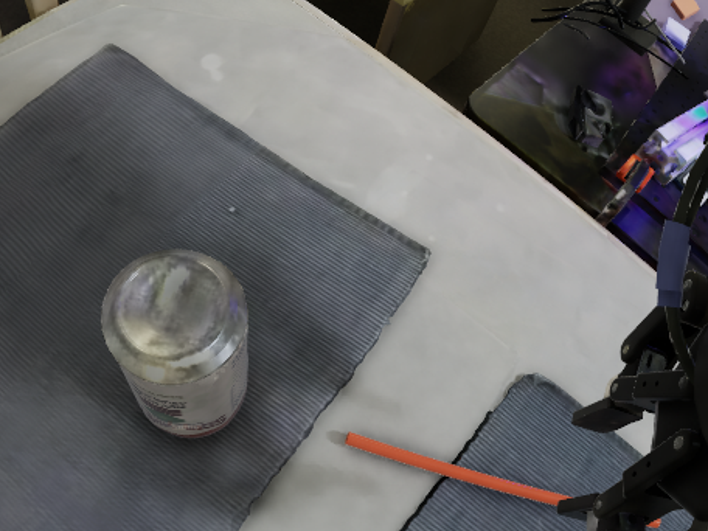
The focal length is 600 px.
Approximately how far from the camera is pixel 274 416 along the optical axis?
0.35 m

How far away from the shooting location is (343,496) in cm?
34.2

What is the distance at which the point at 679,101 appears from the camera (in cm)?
61.3

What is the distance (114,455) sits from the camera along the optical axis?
324 mm

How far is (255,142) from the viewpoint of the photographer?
0.45 meters

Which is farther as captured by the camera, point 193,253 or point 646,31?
point 646,31

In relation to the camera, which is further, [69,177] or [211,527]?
[69,177]

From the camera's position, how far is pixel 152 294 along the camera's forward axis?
25.5 centimetres

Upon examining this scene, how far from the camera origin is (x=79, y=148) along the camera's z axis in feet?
1.36

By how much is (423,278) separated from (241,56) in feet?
0.82

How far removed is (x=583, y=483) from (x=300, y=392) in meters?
0.20

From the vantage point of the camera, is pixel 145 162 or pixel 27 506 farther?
pixel 145 162

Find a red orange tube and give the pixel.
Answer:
(548, 499)

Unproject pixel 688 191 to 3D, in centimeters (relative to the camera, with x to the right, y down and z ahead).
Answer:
(11.5, -2.5, 18.4)

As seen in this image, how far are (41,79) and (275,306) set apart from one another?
28.3 cm

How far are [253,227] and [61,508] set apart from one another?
0.22 meters

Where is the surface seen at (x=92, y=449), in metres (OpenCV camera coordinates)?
(-0.155, 0.108, 0.323)

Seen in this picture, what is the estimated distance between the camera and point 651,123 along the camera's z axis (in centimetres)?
57.9
